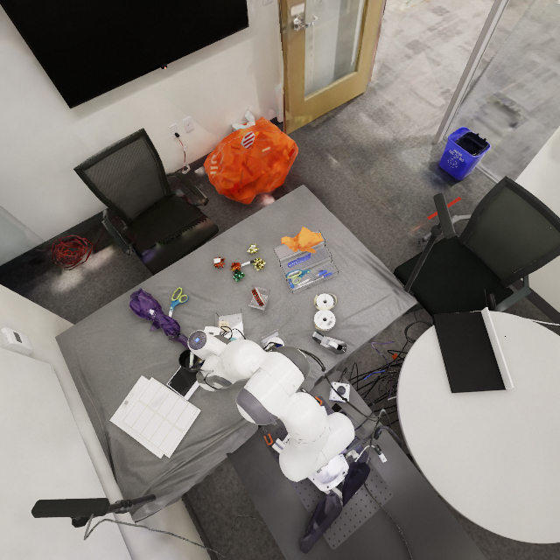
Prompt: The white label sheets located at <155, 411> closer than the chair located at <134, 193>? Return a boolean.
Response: true

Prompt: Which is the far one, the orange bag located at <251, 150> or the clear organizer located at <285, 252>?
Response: the orange bag

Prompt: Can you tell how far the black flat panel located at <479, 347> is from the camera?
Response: Around 1.60 metres.

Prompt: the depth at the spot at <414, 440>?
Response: Looks like 1.47 metres.

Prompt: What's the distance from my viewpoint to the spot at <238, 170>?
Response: Around 2.65 metres.

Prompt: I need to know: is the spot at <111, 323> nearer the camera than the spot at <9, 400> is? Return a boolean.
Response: false

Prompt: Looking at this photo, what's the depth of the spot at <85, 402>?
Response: 1.58 metres or so.

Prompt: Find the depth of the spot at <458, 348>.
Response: About 1.60 metres from the camera.

